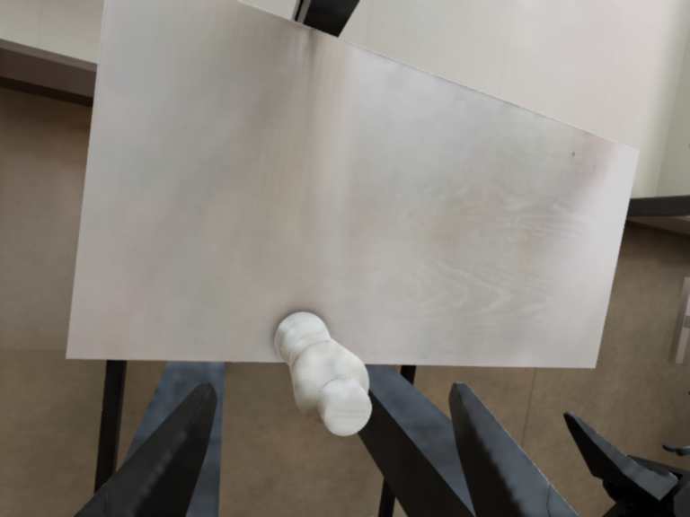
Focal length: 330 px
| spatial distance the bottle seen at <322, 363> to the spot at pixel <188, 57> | 0.337 meters |
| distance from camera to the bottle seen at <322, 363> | 0.271 meters |
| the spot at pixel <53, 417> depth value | 0.968 meters |
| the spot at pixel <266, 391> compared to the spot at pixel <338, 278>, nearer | the spot at pixel <338, 278> |
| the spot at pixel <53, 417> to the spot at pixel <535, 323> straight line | 1.292 meters |
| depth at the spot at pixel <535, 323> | 0.548 meters |
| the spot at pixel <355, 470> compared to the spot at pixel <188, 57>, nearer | the spot at pixel <188, 57> |
